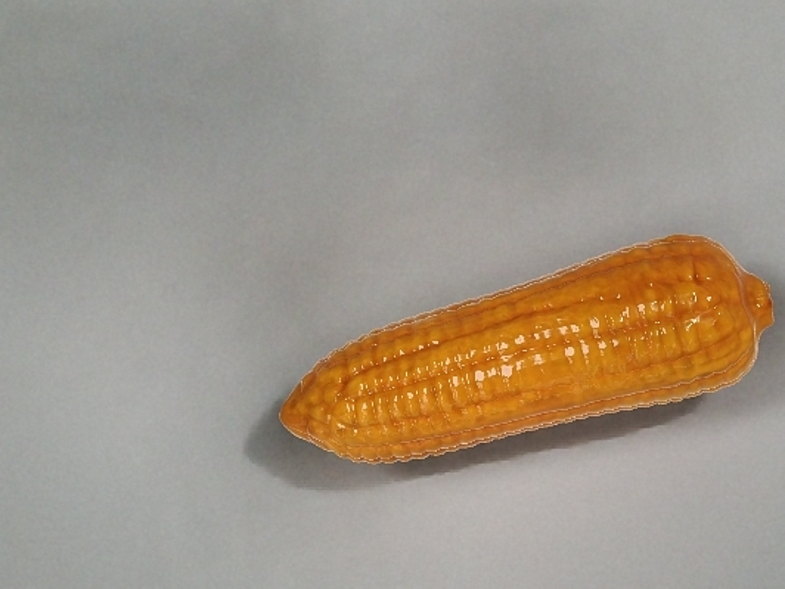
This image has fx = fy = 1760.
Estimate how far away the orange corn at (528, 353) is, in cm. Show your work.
Physical size ≈ 13.6 cm
Edge pixels: (279, 416), (770, 294)
Apparent size = √((770 − 279)² + (416 − 294)²) = 506 px
Depth = focal length × physical size / apparent size = 1760 × 13.6 / 506 = 47.3 cm
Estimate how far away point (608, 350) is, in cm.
45.3
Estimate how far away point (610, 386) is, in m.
0.46
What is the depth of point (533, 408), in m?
0.46
